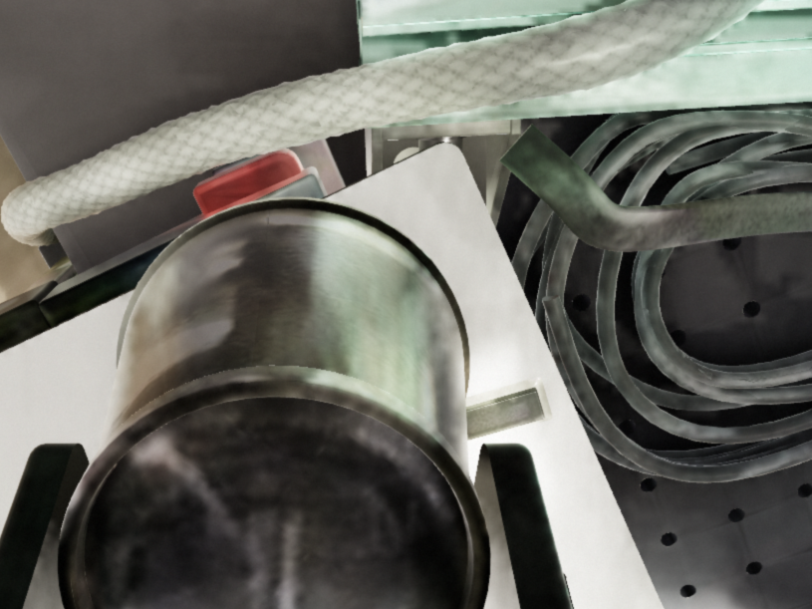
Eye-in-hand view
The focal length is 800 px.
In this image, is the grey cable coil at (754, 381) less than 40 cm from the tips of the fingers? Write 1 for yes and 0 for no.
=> 1
